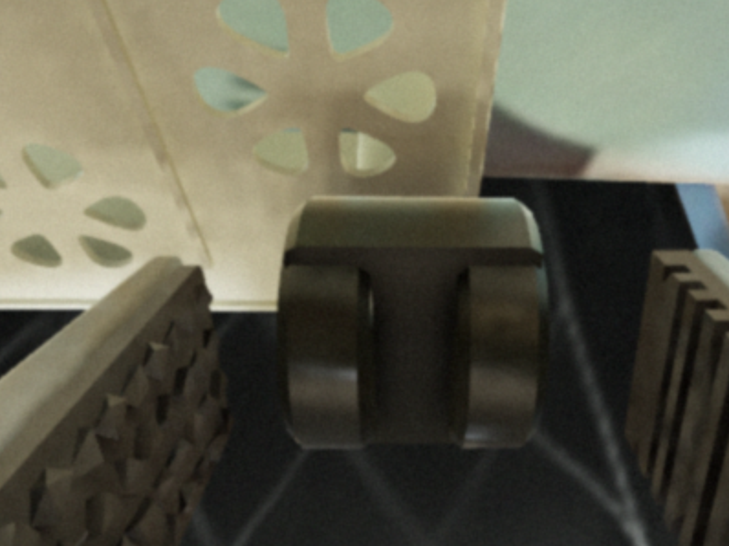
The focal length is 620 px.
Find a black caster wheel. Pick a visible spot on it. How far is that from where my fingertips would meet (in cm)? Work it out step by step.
Where the fingertips would meet: at (434, 349), depth: about 7.1 cm
Black caster wheel: at (389, 277), depth: about 6.5 cm
Forward = object depth - fingertip depth = 6.5 - 7.1 = -0.6 cm
Right of the fingertips: about -0.5 cm
Down from the fingertips: about -0.8 cm
Total distance = sqrt(forward^2 + right^2 + down^2) = sqrt((-0.6)^2 + (-0.5)^2 + (-0.8)^2) = 1.1 cm
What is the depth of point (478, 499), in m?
0.22
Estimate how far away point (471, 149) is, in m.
0.08
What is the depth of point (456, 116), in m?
0.08
